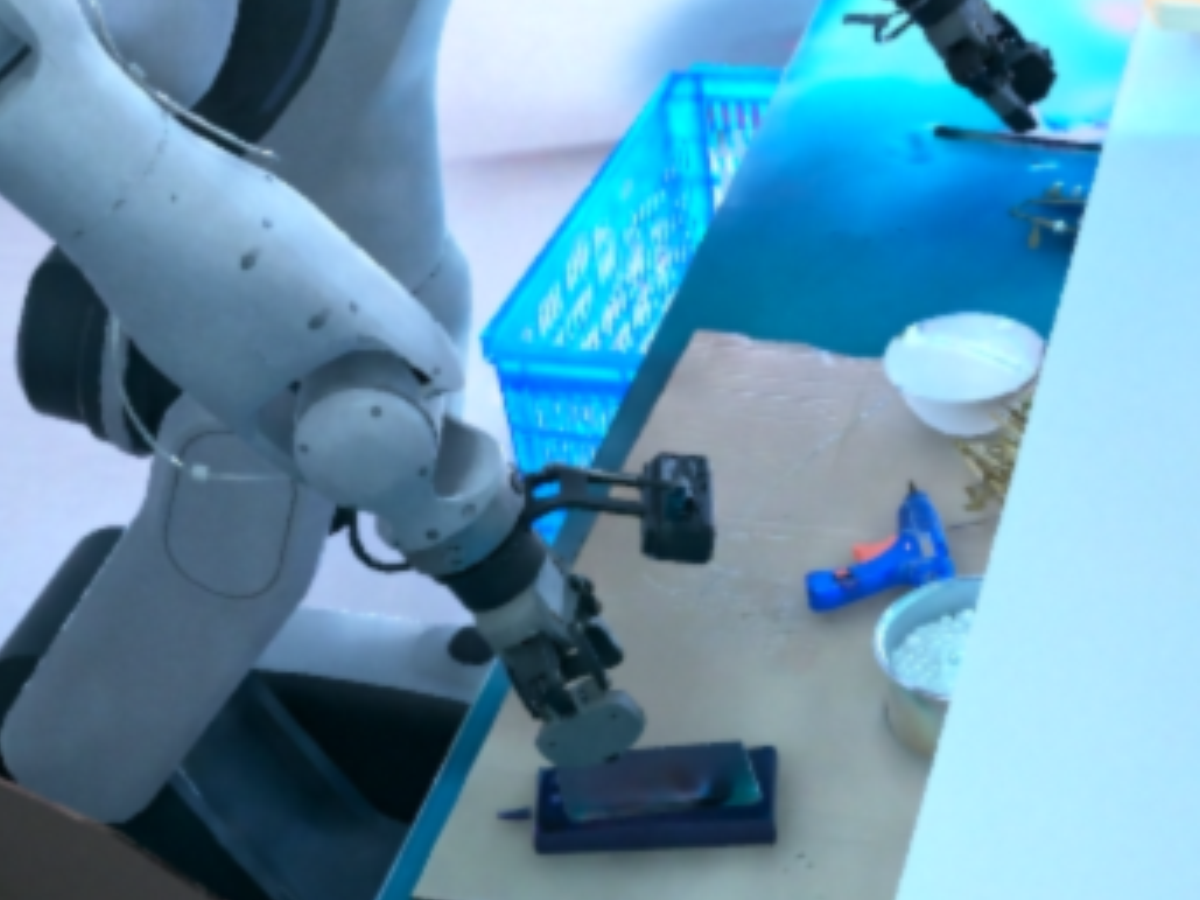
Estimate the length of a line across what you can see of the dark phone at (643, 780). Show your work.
True size ~ 11.9 cm
Endpoints: (560, 789), (751, 770)
Size in the image = sqrt((751 - 560)**2 + (789 - 770)**2) = 192 px
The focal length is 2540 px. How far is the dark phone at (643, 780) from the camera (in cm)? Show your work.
Depth = focal length * true size / size in the image = 2540 * 11.9 / 192 = 157.4 cm
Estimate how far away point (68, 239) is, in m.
1.204
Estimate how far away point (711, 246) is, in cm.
215.6
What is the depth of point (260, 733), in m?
2.236
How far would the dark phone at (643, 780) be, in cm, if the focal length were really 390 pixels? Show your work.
Depth = focal length * true size / size in the image = 390 * 11.9 / 192 = 24.2 cm
